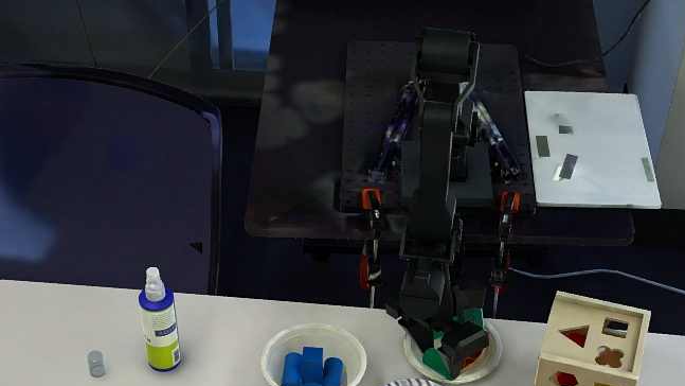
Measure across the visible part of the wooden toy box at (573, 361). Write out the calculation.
Physical size: about 14.1 cm
Endpoints: (538, 354), (639, 374)
Size in pixels = sqrt((639 - 538)^2 + (374 - 354)^2) = 103 px
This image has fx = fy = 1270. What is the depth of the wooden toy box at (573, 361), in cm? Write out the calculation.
Depth = focal length * physical size / size in pixels = 1270 * 14.1 / 103 = 173.9 cm
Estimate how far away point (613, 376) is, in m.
1.758
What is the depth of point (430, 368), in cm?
193.0
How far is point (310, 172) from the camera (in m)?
2.033
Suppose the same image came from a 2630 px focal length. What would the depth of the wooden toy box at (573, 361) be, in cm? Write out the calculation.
Depth = focal length * physical size / size in pixels = 2630 * 14.1 / 103 = 360.0 cm
